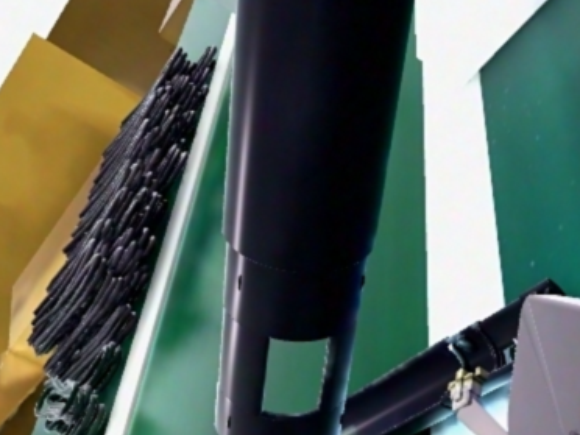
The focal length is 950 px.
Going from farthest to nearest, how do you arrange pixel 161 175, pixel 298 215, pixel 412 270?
pixel 161 175, pixel 412 270, pixel 298 215

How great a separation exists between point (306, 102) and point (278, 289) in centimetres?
4.5

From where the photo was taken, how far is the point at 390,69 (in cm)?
19.1

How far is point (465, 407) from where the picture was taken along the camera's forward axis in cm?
26.7

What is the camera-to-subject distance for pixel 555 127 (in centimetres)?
46.7

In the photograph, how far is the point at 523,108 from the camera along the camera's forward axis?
50.6 centimetres

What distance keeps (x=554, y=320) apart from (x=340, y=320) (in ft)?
0.464

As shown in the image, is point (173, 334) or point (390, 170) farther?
point (173, 334)

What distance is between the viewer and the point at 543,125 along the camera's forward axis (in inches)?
18.84

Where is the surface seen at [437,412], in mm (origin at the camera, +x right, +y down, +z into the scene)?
(60, 80, 395)

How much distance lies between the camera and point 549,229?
425 mm

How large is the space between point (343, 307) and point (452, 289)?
0.260m

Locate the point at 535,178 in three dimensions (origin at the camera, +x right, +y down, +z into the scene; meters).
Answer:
(0.115, -0.018, 0.458)

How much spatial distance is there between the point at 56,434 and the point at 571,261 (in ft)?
2.693

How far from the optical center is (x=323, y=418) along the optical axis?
9.15 inches

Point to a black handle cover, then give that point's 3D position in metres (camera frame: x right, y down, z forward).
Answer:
(307, 58), at (0.003, -0.030, 0.183)

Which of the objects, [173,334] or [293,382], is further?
[173,334]

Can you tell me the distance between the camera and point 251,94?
0.192m
